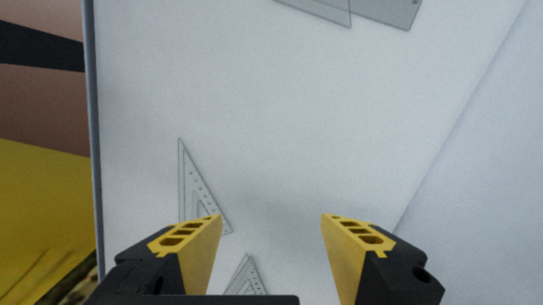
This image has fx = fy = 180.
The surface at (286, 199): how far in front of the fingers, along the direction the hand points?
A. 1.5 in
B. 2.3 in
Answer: B
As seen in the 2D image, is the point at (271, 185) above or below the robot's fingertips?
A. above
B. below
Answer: A
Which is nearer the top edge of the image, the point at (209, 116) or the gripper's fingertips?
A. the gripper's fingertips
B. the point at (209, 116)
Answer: B
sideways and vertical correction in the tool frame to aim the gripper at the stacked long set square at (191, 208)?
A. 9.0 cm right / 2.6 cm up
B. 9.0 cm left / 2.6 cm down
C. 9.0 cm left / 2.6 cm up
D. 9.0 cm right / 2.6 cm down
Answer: B
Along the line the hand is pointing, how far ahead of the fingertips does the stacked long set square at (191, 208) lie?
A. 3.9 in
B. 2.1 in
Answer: B
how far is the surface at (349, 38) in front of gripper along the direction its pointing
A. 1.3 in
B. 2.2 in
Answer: B
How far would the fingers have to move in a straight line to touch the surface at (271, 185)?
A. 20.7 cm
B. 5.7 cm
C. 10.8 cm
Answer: B
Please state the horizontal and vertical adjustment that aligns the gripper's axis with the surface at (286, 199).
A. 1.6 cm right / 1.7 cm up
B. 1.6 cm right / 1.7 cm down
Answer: B
